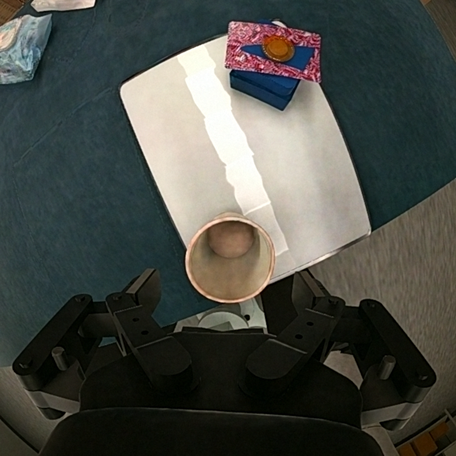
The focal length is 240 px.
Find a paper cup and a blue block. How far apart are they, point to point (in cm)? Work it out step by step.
Paper cup: at (238, 270), depth: about 23.7 cm
Blue block: at (284, 88), depth: about 18.0 cm
Difference in the image plane: about 17.3 cm
Depth difference = 23.7 - 18.0 = 5.7 cm
Straight-line distance = sqrt(difference in the image plane^2 + depth difference^2) = sqrt(17.3^2 + 5.7^2) = 18.2 cm
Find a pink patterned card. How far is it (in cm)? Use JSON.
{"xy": [240, 29], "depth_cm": 16.3}
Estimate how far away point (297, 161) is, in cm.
24.7
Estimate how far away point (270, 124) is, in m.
0.240
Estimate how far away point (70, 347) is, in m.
0.069
